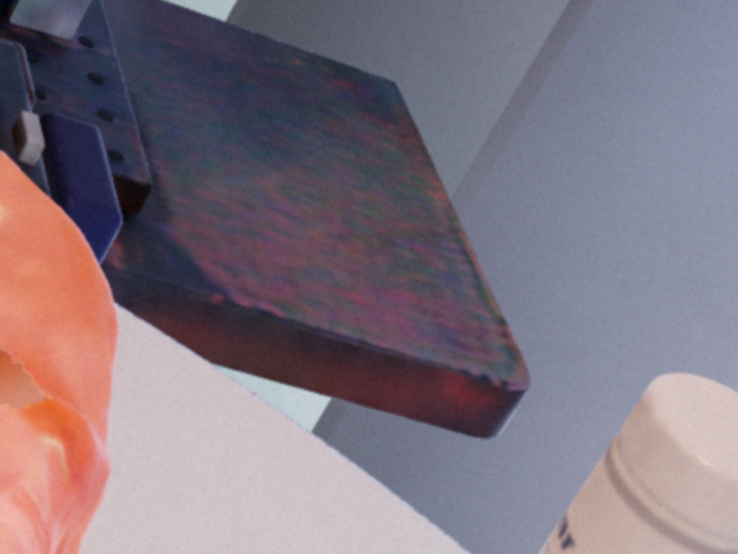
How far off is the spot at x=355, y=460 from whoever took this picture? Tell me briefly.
Depth: 8.2 ft.
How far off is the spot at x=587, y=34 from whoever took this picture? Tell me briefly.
Depth: 7.5 ft.
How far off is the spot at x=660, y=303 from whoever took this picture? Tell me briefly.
Depth: 8.0 ft.
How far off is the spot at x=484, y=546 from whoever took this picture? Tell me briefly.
Depth: 8.4 ft.
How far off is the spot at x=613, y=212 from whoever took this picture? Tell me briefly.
Depth: 7.8 ft.
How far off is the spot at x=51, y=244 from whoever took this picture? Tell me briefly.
Depth: 1.6 ft.
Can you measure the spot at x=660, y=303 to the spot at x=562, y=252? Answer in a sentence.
It's about 0.4 ft.
